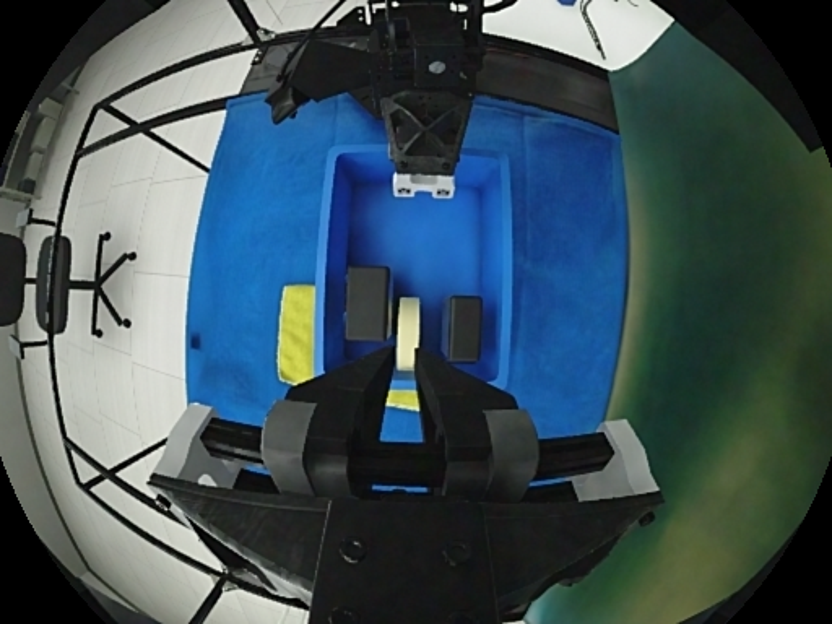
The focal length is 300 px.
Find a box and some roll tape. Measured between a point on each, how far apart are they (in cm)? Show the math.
Box: at (361, 281), depth ≈ 27.1 cm
Roll tape: at (410, 319), depth ≈ 26.7 cm
Gap across the image ≈ 5.6 cm
Depth gap = 27.1 - 26.7 = 0.4 cm
Distance = √(gap across the image² + depth gap²) = √(5.6² + 0.4²) = 5.6 cm
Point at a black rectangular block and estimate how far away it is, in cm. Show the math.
Pixel: (468, 320)
Opposite edges: (460, 362), (463, 295)
Size in pixels = √((463 - 460)² + (362 - 295)²) = 67 px
Real size ≈ 5.9 cm
Depth = focal length × real size / size in pixels = 300 × 5.9 / 67 = 26.4 cm
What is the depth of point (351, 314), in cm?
27.2
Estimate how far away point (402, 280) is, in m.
0.334
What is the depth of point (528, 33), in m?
0.411
